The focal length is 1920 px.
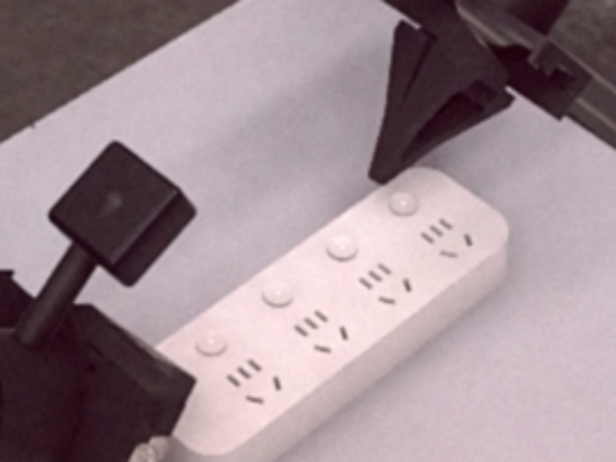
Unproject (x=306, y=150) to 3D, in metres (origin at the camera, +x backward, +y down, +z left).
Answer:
(-1.002, -0.042, 0.001)

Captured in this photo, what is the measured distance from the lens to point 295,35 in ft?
3.489

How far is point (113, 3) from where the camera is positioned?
81.06 inches

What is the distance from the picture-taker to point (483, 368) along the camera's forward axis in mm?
906

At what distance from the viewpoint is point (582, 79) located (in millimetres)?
915

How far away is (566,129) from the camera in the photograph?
1.016 metres

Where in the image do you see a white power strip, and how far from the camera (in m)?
(304, 318), 0.885 m

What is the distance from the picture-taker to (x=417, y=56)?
2.957ft

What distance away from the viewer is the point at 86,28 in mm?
2030

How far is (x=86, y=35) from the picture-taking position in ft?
6.637
